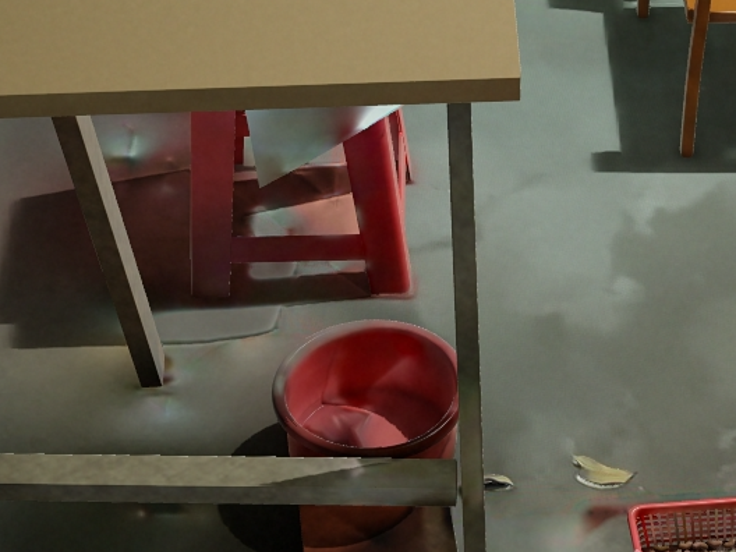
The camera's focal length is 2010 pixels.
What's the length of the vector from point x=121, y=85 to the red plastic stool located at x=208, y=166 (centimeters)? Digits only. 79
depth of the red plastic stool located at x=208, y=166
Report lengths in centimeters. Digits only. 286
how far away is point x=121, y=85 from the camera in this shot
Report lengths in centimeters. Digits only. 207
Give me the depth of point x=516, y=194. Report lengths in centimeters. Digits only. 315
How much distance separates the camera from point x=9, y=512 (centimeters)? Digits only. 268
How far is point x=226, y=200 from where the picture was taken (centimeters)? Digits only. 289
